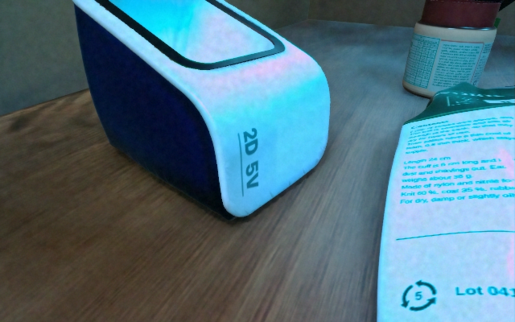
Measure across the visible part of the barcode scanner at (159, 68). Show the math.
True size ≈ 13.6 cm
Edges: (75, 16), (315, 166)
Apparent size = √((315 − 75)² + (166 − 16)²) = 283 px
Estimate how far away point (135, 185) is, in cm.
17.8
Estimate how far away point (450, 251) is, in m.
0.109
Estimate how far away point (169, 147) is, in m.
0.150
